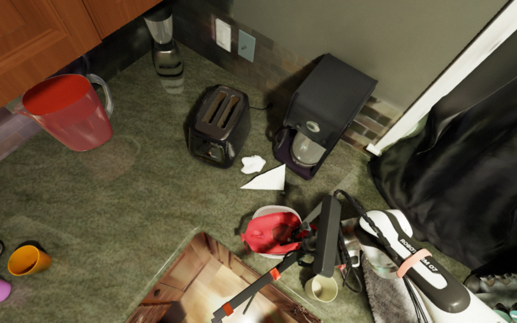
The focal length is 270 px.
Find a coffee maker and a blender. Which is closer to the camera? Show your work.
Coffee maker: pixel (328, 84), depth: about 81.5 cm
Blender: pixel (164, 63), depth: about 116.3 cm
Compare the depths: 81.5 < 116.3
Closer: coffee maker
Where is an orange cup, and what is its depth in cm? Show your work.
Location: (21, 259)
Endpoints: (27, 245), (30, 274)
Apparent size = sqrt((30 - 27)^2 + (274 - 245)^2) = 29 px
Real size: about 8.3 cm
Distance = focal length * real size / apparent size = 270 * 8.3 / 29 = 77.3 cm
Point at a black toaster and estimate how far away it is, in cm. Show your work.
Location: (212, 141)
Endpoints: (204, 163), (236, 89)
Apparent size = sqrt((236 - 204)^2 + (163 - 89)^2) = 81 px
Real size: about 29.9 cm
Distance = focal length * real size / apparent size = 270 * 29.9 / 81 = 99.7 cm
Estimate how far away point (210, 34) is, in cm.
116.7
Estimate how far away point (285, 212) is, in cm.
89.3
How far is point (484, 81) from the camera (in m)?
0.69
